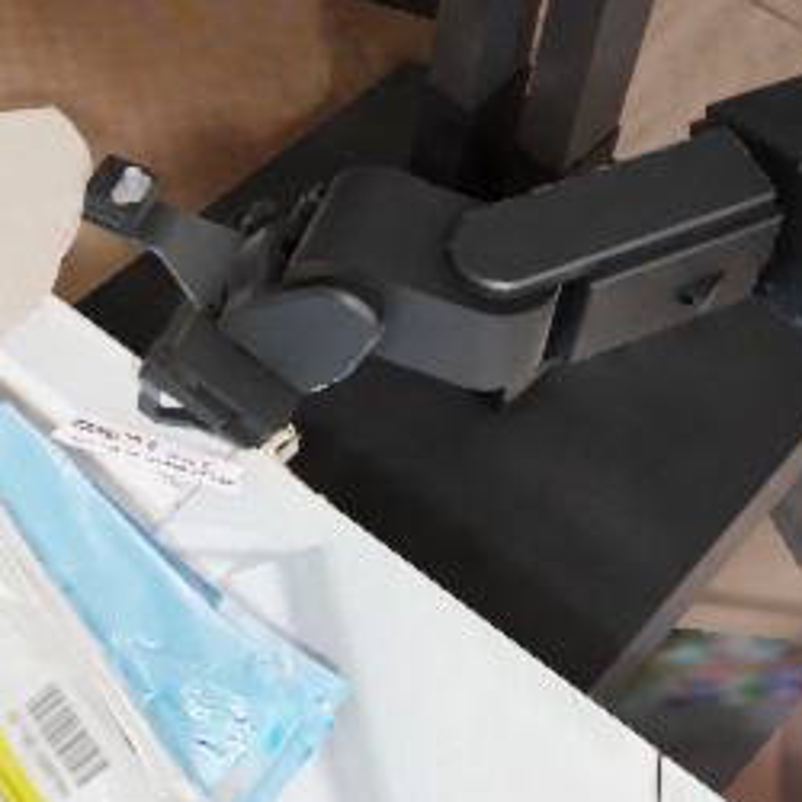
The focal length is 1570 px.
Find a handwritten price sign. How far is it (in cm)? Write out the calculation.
Position in the image: (232, 476)
Endpoints: (64, 425), (243, 478)
Apparent size = √((243 - 64)² + (478 - 425)²) = 187 px
Real size ≈ 10.5 cm
Distance from the camera = focal length · real size / apparent size = 1570 · 10.5 / 187 = 88.2 cm
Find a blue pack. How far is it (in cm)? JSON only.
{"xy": [149, 627], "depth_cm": 73.4}
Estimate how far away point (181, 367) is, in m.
0.709
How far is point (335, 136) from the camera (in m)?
1.688
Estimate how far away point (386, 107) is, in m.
1.724
